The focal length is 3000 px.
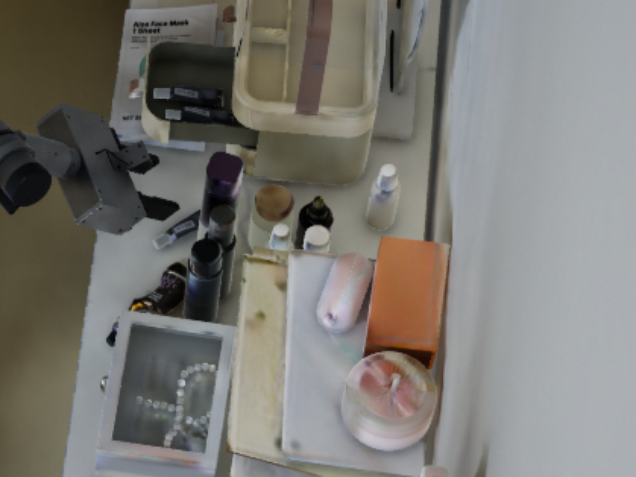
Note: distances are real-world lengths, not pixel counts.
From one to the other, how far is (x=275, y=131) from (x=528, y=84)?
945mm

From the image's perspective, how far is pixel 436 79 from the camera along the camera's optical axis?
4042 millimetres

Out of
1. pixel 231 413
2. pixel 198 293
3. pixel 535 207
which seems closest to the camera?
pixel 535 207

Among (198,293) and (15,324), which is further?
(15,324)

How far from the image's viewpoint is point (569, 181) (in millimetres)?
2321

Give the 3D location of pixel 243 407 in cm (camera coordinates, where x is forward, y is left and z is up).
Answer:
(333.0, 8.3, -18.8)

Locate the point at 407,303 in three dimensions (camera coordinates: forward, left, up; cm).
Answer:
(337.3, -10.1, -7.2)

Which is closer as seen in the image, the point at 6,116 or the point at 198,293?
the point at 198,293

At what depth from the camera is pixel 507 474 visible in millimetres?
2516

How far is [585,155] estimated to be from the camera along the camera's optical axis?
2242 millimetres

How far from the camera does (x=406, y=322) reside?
335.9cm

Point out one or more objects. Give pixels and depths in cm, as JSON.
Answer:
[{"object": "cream cosmetic organizer", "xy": [336, 37], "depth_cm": 350.4}, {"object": "round pink container", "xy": [399, 430], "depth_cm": 327.2}, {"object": "cream booklet", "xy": [264, 429], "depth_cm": 331.9}, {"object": "gray jewelry box", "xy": [193, 374], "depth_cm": 347.6}]

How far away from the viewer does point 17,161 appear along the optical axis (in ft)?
10.76

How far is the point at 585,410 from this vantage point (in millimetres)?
2062

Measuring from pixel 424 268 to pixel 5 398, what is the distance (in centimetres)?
116.8

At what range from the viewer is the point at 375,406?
10.748 ft

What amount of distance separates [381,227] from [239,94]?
24.9 cm

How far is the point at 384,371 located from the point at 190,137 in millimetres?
522
